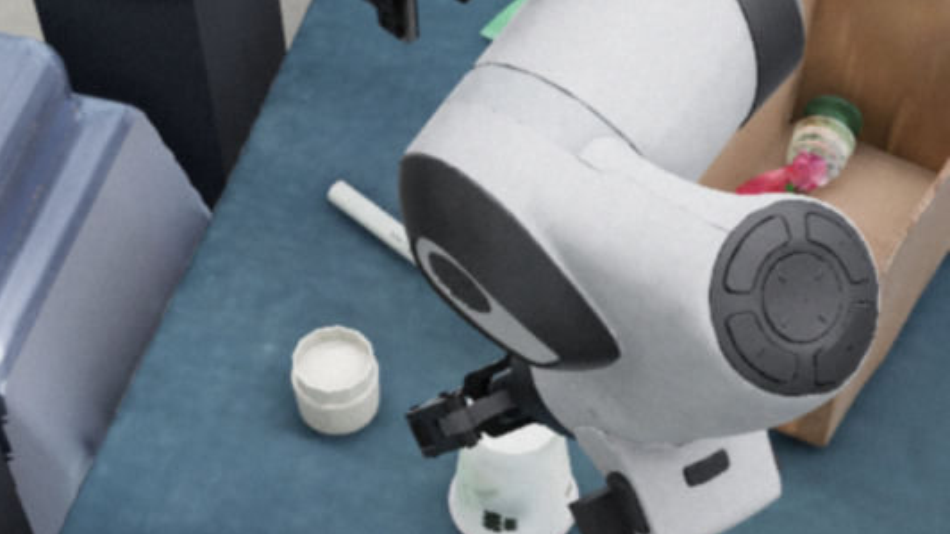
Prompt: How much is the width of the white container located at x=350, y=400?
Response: The white container located at x=350, y=400: about 5.0 cm.

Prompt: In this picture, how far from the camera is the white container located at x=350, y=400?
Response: Maybe 109.3 cm.

